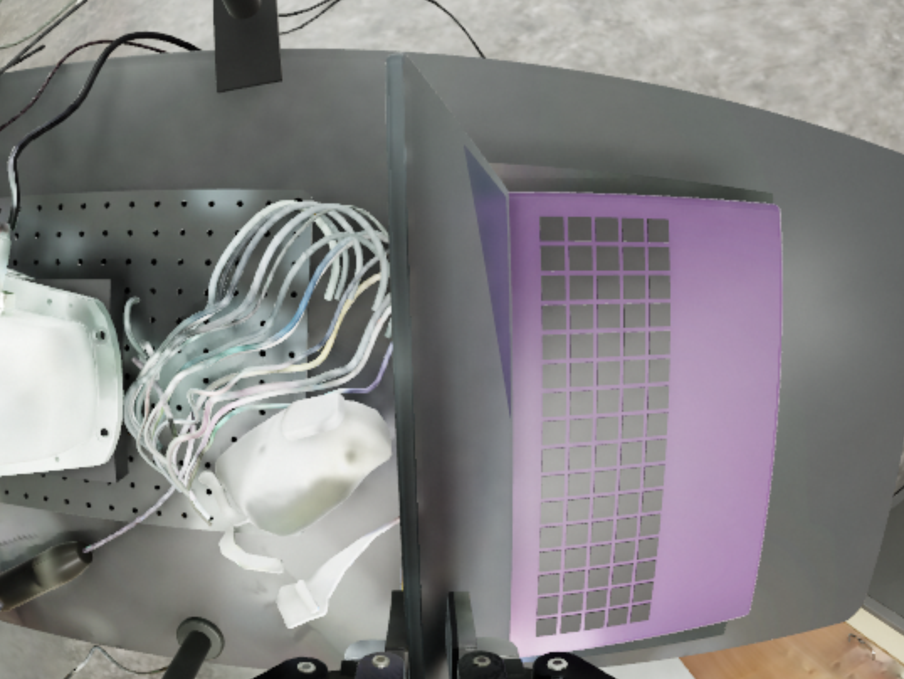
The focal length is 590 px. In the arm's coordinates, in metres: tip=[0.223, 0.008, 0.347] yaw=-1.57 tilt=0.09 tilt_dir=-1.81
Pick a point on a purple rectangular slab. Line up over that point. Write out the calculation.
Purple rectangular slab: pixel (629, 313)
Going straight down, the gripper lands at: (397, 414)
Error right in the picture ≈ 0.149 m
Error up in the picture ≈ 0.094 m
Picture right, in the arm's axes = (cos(yaw), sin(yaw)) = (cos(-1.57), sin(-1.57)) = (0.001, -1.000)
Picture up, in the arm's axes = (-sin(yaw), cos(yaw)) = (1.000, 0.001)
Move = error right × picture right + error up × picture up = 0.149 × (0.001, -1.000) + 0.094 × (1.000, 0.001) = (0.094, -0.149) m
Target = tip + move = (0.223, 0.008) + (0.094, -0.149) = (0.317, -0.141) m
Distance to move = √(0.094² + (-0.149)²) = 0.176 m
Lined up to begin with (within 0.02 m)? 0.176 ≥ 0.02, so no
